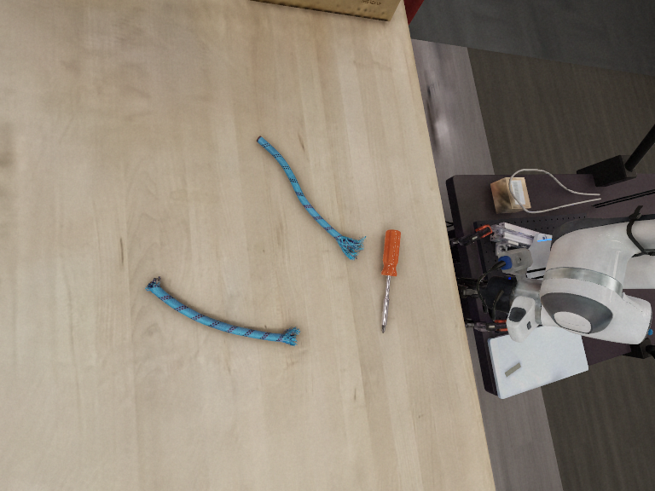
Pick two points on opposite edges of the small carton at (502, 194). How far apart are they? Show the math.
True size ≈ 9.9 cm
Edges: (496, 180), (510, 212)
Size in the image = √((510 − 496)² + (212 − 180)²) = 35 px
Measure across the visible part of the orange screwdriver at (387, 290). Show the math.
True size ≈ 18.9 cm
Edges: (383, 333), (393, 229)
Size in the image = √((393 − 383)² + (333 − 229)²) = 104 px
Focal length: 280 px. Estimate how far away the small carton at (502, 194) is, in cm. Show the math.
Distance from the camera = focal length × true size / size in the image = 280 × 9.9 / 35 = 79.2 cm
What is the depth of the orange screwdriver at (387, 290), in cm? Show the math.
Distance from the camera = focal length × true size / size in the image = 280 × 18.9 / 104 = 50.9 cm
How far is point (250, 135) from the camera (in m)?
0.493
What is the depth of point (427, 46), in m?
1.817
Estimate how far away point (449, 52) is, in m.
1.864
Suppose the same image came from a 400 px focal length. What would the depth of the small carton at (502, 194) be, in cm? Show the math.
Distance from the camera = focal length × true size / size in the image = 400 × 9.9 / 35 = 113.1 cm
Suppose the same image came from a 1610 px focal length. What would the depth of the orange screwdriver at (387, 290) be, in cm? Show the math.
Distance from the camera = focal length × true size / size in the image = 1610 × 18.9 / 104 = 292.6 cm
